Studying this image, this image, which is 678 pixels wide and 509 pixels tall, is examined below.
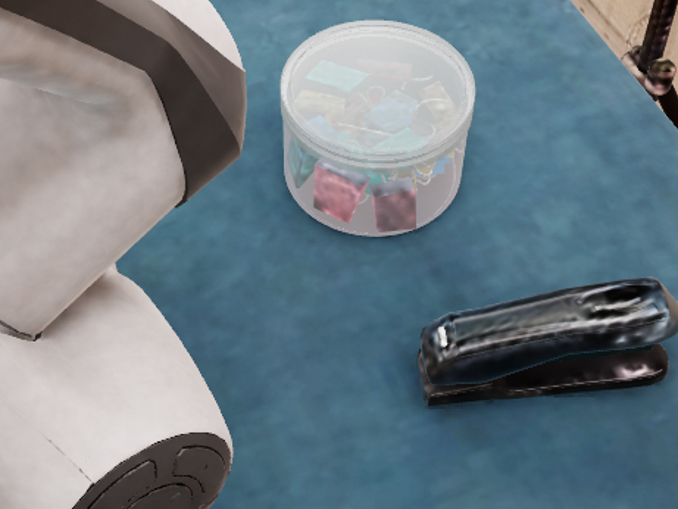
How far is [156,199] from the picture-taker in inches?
14.66

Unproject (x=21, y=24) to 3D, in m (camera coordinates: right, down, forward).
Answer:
(-0.065, -0.047, 0.247)

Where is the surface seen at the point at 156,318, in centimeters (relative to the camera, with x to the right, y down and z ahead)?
(-6.5, 2.3, 43.6)

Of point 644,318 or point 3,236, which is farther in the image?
point 644,318

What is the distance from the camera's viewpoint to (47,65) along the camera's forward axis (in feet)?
0.890

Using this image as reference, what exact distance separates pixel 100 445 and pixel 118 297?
0.071 meters

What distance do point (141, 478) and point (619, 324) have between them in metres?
0.257

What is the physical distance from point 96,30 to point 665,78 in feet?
2.978

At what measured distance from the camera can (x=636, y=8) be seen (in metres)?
1.592

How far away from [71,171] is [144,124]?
0.025m

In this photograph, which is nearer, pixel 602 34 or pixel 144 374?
pixel 144 374

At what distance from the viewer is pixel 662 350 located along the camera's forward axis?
600 millimetres

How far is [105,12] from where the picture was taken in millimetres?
276

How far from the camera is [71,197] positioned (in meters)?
0.351

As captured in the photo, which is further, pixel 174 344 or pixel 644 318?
pixel 644 318

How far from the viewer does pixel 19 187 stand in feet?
1.128

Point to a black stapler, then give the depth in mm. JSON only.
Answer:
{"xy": [512, 347], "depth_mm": 556}

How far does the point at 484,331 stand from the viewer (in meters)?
0.559
